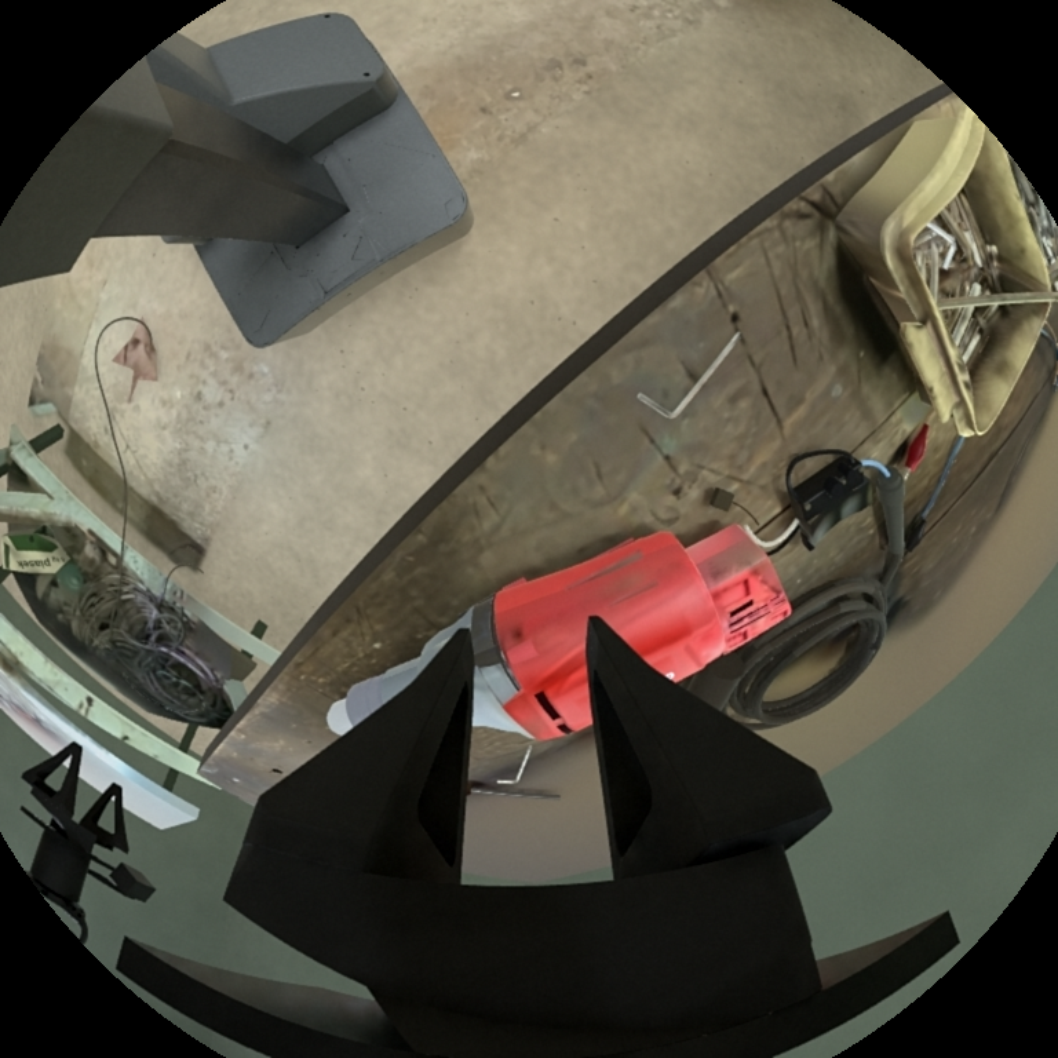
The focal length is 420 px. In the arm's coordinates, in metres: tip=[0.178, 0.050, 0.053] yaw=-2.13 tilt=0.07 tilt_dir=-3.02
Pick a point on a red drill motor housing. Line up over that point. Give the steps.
Red drill motor housing: pixel (649, 575)
Going straight down, the gripper lands at: (515, 479)
Offset right in the picture ≈ 0.056 m
Offset up in the picture ≈ -0.027 m
Picture right, in the arm's axes = (cos(yaw), sin(yaw)) = (cos(-2.13), sin(-2.13)) = (-0.531, -0.848)
Picture up, in the arm's axes = (-sin(yaw), cos(yaw)) = (0.848, -0.531)
Move = offset right × picture right + offset up × picture up = 0.056 × (-0.531, -0.848) + (-0.027) × (0.848, -0.531) = (-0.053, -0.033) m
New position = tip + move = (0.178, 0.050) + (-0.053, -0.033) = (0.125, 0.017) m
Distance to move = √((-0.053)² + (-0.033)²) = 0.062 m
Lined up before the move (within 0.02 m)? 0.062 ≥ 0.02, so no
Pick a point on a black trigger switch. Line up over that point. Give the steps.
Black trigger switch: pixel (836, 481)
Going straight down, the gripper lands at: (515, 479)
Offset right in the picture ≈ 0.175 m
Offset up in the picture ≈ 0.006 m
Picture right, in the arm's axes = (cos(yaw), sin(yaw)) = (cos(-2.13), sin(-2.13)) = (-0.531, -0.848)
Picture up, in the arm's axes = (-sin(yaw), cos(yaw)) = (0.848, -0.531)
Move = offset right × picture right + offset up × picture up = 0.175 × (-0.531, -0.848) + 0.006 × (0.848, -0.531) = (-0.088, -0.152) m
New position = tip + move = (0.178, 0.050) + (-0.088, -0.152) = (0.090, -0.102) m
Distance to move = √((-0.088)² + (-0.152)²) = 0.176 m
Lined up before the move (within 0.02 m)? 0.176 ≥ 0.02, so no
